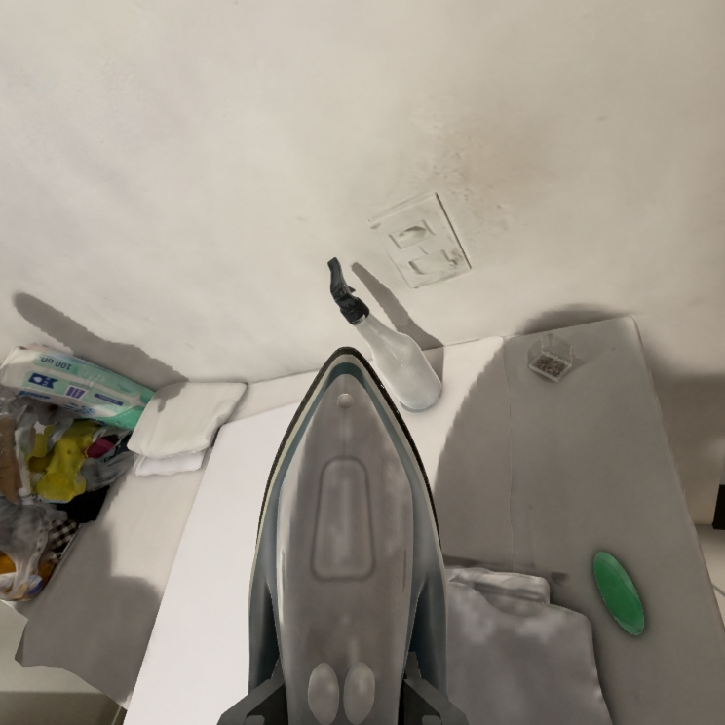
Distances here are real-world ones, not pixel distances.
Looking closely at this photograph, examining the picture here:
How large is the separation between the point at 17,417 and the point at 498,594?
41.15 inches

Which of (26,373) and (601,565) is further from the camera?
(26,373)

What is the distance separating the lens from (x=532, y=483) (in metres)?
0.410

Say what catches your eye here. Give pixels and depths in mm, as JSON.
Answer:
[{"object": "spray bottle", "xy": [403, 370], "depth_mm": 484}, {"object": "green oval lid", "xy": [613, 589], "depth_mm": 320}]

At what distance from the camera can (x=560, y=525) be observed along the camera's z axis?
37.4cm

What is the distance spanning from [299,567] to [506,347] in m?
0.481

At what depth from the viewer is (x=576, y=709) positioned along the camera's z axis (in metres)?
0.282

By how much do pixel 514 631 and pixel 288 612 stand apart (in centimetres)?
29.8

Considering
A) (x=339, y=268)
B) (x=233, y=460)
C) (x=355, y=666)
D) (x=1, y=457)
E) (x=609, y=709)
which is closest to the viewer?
(x=355, y=666)

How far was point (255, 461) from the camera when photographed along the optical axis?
2.222 feet

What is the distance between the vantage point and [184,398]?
87.4 centimetres

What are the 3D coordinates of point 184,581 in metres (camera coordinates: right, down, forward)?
(-0.291, 0.358, 0.602)

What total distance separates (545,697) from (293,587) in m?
0.309

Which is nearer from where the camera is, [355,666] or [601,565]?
[355,666]

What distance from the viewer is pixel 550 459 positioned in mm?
415

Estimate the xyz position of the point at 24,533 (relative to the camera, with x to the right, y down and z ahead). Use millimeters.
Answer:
(-756, 383, 825)

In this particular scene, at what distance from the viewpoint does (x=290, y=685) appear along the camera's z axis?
0.112 metres

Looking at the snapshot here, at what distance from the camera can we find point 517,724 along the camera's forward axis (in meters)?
0.290
